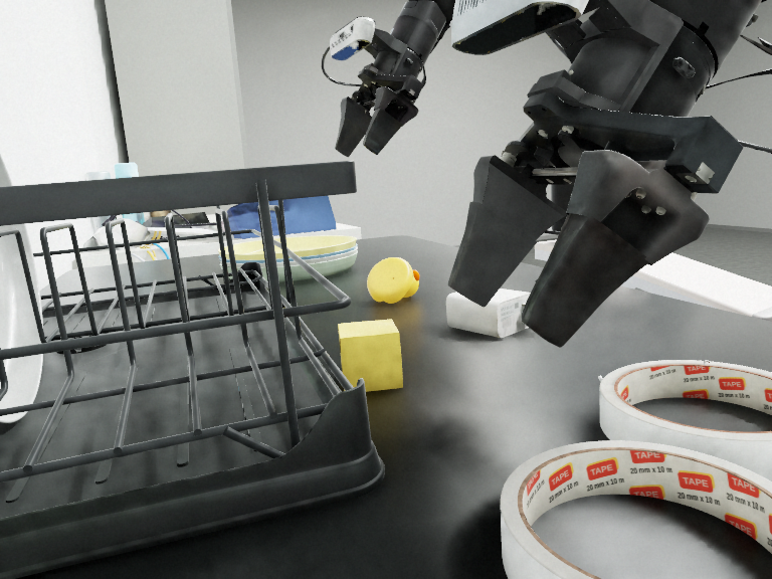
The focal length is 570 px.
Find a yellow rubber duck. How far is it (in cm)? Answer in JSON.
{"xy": [381, 283], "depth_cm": 55.4}
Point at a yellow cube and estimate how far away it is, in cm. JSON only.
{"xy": [363, 351], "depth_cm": 33.0}
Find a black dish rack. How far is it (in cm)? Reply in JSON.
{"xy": [315, 175], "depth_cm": 21.4}
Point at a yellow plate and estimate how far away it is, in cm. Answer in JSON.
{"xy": [318, 244], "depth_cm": 85.3}
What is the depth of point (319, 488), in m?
0.223
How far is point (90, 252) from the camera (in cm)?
119.1
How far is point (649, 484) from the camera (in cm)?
21.3
